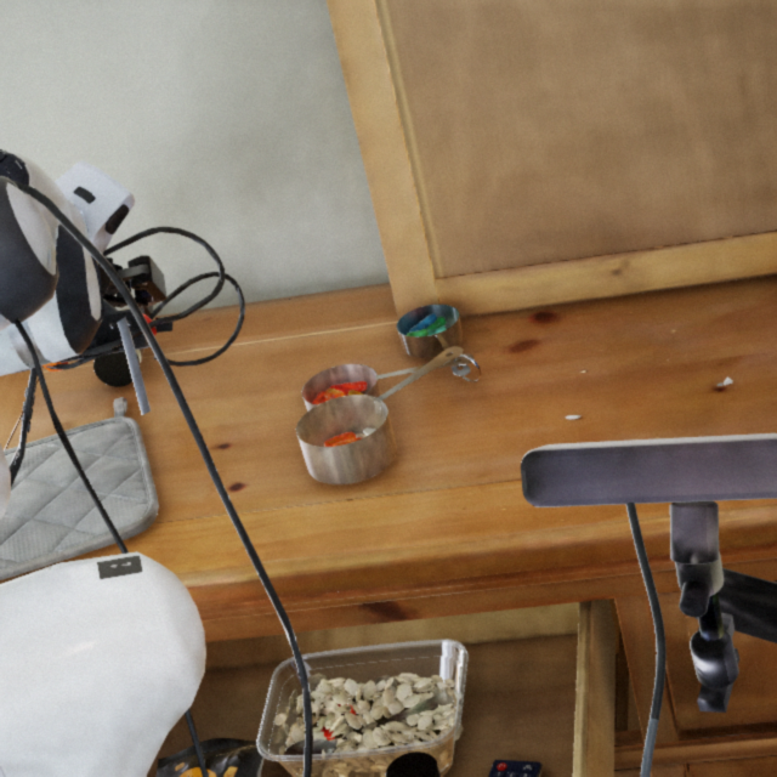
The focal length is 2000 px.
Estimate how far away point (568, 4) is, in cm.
181.6
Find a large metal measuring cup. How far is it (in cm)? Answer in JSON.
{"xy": [362, 407], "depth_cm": 180.3}
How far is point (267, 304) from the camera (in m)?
2.086
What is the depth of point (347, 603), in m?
1.735
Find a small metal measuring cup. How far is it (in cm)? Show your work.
Position in the image: (424, 347)
Endpoints: (400, 338), (460, 324)
Size in the image = √((460 − 400)² + (338 − 324)²) = 62 px
Actual size ≈ 5.8 cm
Distance = focal length × actual size / size in the image = 2000 × 5.8 / 62 = 187.1 cm
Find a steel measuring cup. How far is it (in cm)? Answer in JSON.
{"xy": [353, 375], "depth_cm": 187.4}
